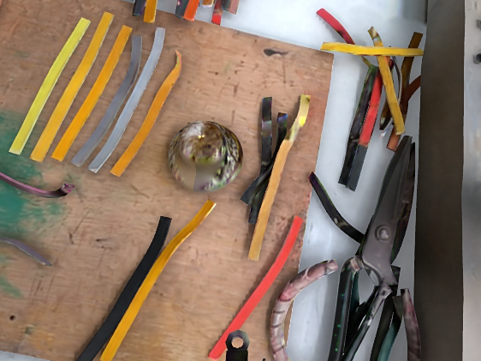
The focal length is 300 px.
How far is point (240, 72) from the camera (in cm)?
29.0
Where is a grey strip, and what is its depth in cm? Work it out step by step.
Location: (121, 92)
Endpoints: (79, 168), (141, 40)
Span in the image = √((141 − 79)² + (168 − 40)²) = 142 px
Physical span ≈ 12.8 cm
Depth = focal length × physical span ÷ span in the image = 300 × 12.8 ÷ 142 = 27.0 cm
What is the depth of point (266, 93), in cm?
28.8
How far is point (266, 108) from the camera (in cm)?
28.0
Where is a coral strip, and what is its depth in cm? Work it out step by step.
Location: (293, 232)
Endpoints: (214, 360), (302, 219)
Span in the image = √((302 − 214)² + (360 − 219)²) = 166 px
Physical span ≈ 13.3 cm
Depth = focal length × physical span ÷ span in the image = 300 × 13.3 ÷ 166 = 24.0 cm
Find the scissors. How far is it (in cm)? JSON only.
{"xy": [401, 174], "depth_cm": 27.9}
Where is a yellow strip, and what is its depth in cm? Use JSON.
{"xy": [379, 50], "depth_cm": 29.1}
